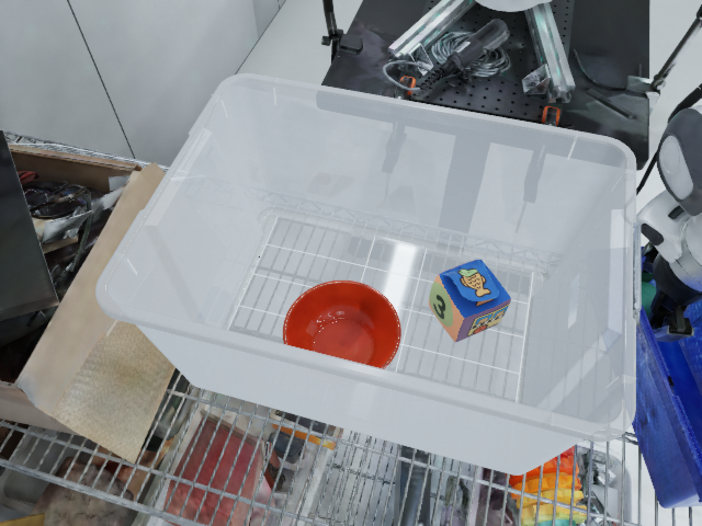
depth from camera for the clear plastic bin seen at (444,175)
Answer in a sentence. The estimated depth of the clear plastic bin seen at (444,175) from the camera is 83.7 cm.
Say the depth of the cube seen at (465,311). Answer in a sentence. The picture puts the cube seen at (465,311) at a depth of 78.6 cm.
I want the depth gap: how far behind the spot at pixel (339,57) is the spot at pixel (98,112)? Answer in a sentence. The spot at pixel (98,112) is farther from the camera than the spot at pixel (339,57) by 40.8 cm.
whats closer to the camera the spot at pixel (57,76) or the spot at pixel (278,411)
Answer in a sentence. Between the spot at pixel (57,76) and the spot at pixel (278,411), the one more in the foreground is the spot at pixel (278,411).
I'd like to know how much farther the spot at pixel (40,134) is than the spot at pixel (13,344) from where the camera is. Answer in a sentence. The spot at pixel (40,134) sits deeper in the scene than the spot at pixel (13,344), by 72.2 cm.
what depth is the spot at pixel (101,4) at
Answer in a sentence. The distance between the lens and the spot at pixel (101,4) is 148.2 cm.
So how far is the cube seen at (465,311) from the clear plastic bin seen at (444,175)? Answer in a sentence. From the cube seen at (465,311) to the clear plastic bin seen at (444,175) it is 19.7 cm.
